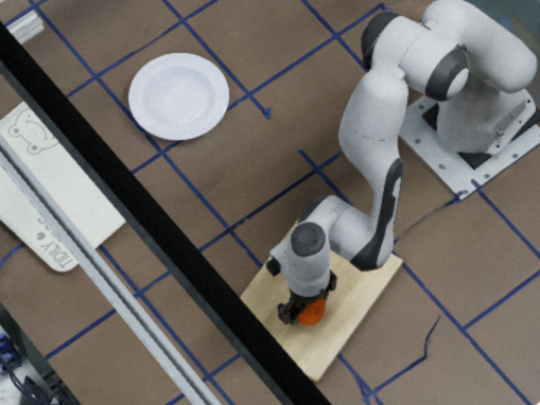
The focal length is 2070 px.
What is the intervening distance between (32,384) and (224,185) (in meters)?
0.597

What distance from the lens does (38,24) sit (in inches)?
144.04

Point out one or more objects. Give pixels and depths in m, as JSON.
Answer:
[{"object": "white round plate", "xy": [162, 105], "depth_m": 4.556}]

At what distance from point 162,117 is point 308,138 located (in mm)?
323

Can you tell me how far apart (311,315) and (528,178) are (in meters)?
0.596

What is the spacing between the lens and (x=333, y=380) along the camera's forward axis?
4.256 metres

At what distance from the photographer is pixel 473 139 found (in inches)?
174.13

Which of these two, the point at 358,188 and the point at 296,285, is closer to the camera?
the point at 296,285

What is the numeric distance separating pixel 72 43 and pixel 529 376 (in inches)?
49.99

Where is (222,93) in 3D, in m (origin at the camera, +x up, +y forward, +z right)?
(0.238, 4.533, -0.105)

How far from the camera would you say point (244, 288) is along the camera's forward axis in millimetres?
4354

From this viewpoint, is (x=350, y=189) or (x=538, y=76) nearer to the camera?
(x=350, y=189)

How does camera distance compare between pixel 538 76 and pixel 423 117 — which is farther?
pixel 538 76

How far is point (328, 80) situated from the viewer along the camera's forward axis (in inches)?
180.56

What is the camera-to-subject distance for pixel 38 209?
11.131 ft

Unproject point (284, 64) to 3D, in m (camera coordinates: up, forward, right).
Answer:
(0.308, 4.607, 0.033)

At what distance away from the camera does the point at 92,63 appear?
461.5 centimetres

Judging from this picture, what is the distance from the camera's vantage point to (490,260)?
4.377 m
